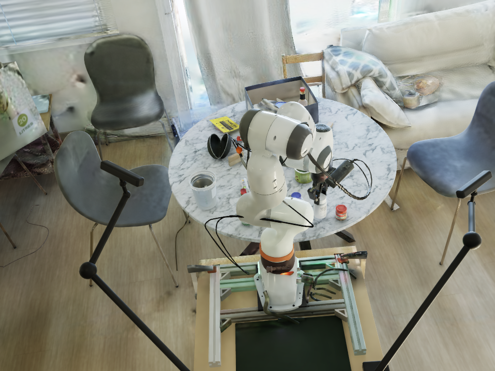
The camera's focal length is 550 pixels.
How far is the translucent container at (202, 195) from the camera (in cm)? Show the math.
Physical size ≈ 16.7 cm
Edge pixels: (202, 170), (202, 209)
Apparent size = 209 − 170 = 39 px
Depth = focal length × physical size / apparent size = 550 × 16.7 / 39 = 235.5 cm
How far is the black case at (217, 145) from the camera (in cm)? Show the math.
Physical size ≈ 11.0 cm
Edge pixels: (207, 146), (230, 145)
Apparent size = √((230 − 207)² + (146 − 145)²) = 23 px
Depth = focal length × physical size / apparent size = 550 × 11.0 / 23 = 263.0 cm
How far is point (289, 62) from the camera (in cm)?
359.4
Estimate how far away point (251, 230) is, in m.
2.229
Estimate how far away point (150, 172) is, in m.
3.012
